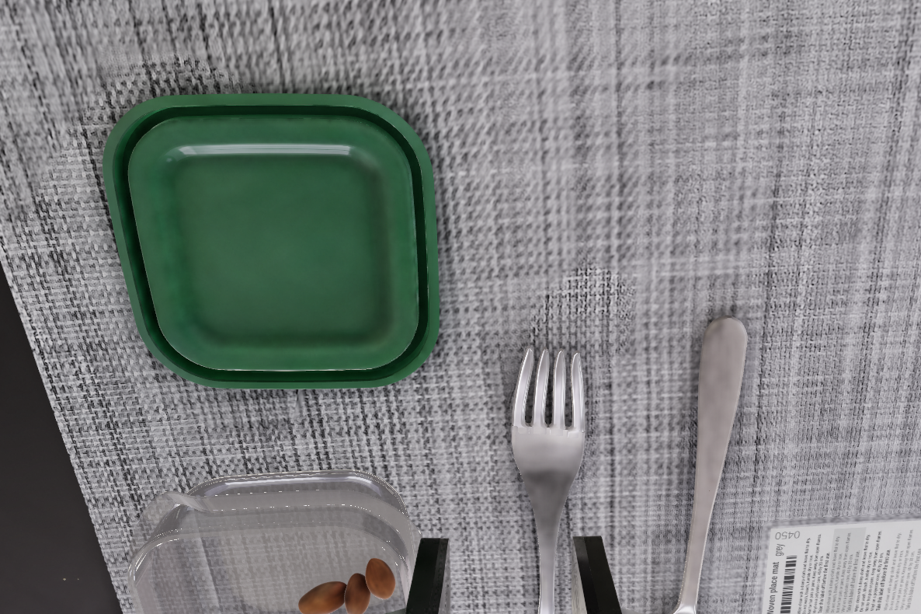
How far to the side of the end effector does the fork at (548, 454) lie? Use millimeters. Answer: The left/right displacement of the fork at (548, 454) relative to the tool tip is 13 millimeters right.
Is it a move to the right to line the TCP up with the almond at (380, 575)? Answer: no
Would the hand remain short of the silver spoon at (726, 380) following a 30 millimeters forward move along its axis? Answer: yes
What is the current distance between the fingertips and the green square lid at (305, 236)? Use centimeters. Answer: The green square lid at (305, 236) sits 11 centimeters from the gripper's fingertips.
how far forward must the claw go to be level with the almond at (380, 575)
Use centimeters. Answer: Along the gripper's pointing direction, the almond at (380, 575) lies ahead of the fingertips by 6 centimeters.
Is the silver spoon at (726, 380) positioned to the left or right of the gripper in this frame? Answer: With respect to the fingers, the silver spoon at (726, 380) is located on the right.
